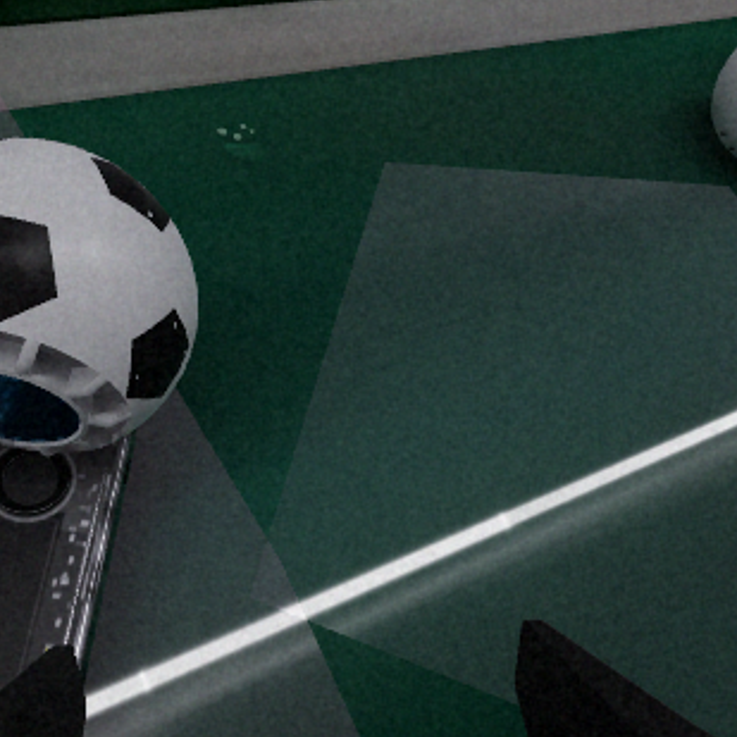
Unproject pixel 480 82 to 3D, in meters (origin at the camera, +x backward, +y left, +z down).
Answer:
(-0.324, -0.045, -0.129)

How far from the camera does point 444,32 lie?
334 mm

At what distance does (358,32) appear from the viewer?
1.034ft

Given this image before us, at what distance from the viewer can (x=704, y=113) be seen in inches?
14.32

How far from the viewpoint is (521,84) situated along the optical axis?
0.332m

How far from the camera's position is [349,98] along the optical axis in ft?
0.960

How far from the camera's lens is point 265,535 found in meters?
0.193

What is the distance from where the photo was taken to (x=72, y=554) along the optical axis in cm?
14.9

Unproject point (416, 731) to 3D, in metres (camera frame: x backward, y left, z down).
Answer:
(-0.181, -0.010, 0.099)

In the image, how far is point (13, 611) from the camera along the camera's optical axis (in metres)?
0.139

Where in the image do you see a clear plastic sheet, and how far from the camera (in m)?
[585, 399], 0.251 m
